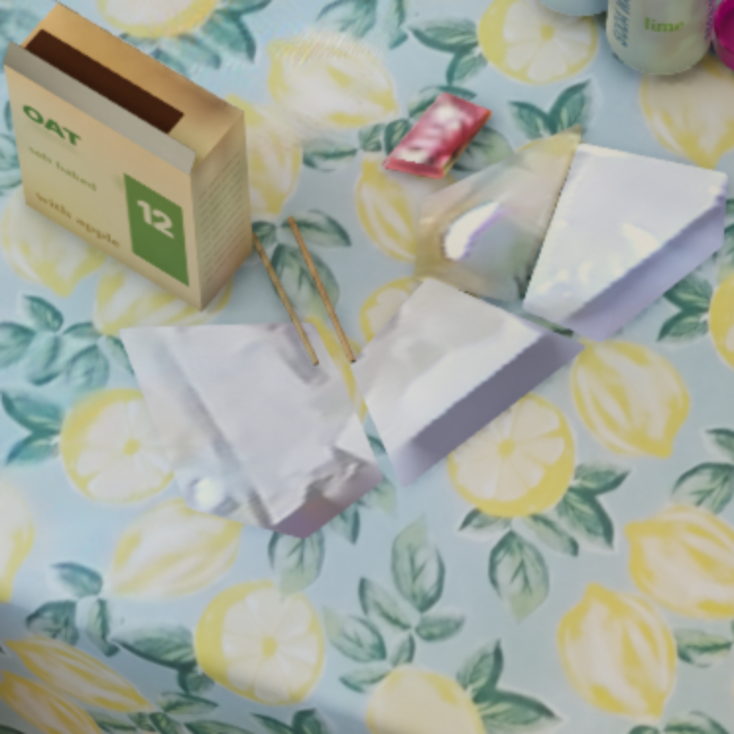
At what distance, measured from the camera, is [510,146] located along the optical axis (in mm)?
2461

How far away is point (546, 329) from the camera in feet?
7.861

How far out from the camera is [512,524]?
7.661ft

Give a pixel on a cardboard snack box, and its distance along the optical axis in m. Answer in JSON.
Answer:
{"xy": [164, 166], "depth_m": 2.282}

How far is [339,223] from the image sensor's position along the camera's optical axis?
2.435 m

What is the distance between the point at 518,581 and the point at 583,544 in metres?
0.045

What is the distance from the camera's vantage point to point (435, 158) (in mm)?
2445

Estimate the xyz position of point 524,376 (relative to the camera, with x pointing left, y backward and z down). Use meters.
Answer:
(-0.093, -2.380, 0.006)

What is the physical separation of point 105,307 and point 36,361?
0.175 feet

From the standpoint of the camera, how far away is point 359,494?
7.688ft

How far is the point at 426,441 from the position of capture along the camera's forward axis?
2359mm

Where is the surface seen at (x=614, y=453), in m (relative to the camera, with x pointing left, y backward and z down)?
(-0.145, -2.357, 0.051)

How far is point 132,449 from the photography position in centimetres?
236.1

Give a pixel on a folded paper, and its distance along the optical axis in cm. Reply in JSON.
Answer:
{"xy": [599, 223], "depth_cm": 242.8}

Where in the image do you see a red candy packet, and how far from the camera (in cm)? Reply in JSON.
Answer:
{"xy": [457, 122], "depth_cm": 245.7}

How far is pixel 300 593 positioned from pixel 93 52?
331mm

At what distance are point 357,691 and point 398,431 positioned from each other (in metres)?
0.167
